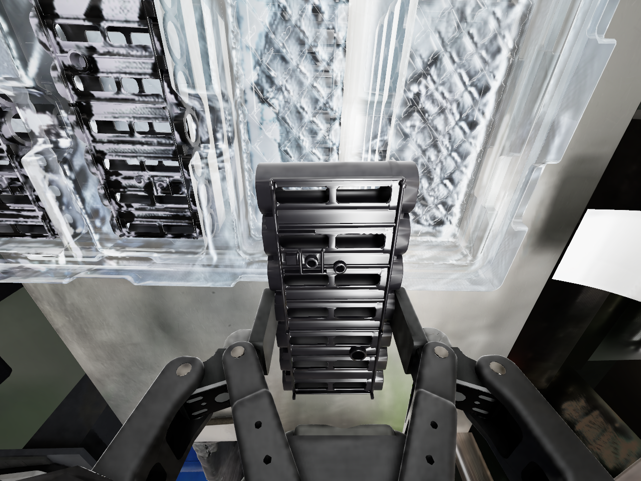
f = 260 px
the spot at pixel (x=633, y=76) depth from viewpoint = 9.5 inches
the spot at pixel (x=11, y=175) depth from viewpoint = 6.3 inches
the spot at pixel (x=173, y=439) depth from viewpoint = 3.7 inches
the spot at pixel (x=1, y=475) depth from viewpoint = 21.7 inches
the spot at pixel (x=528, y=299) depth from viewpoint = 14.7 inches
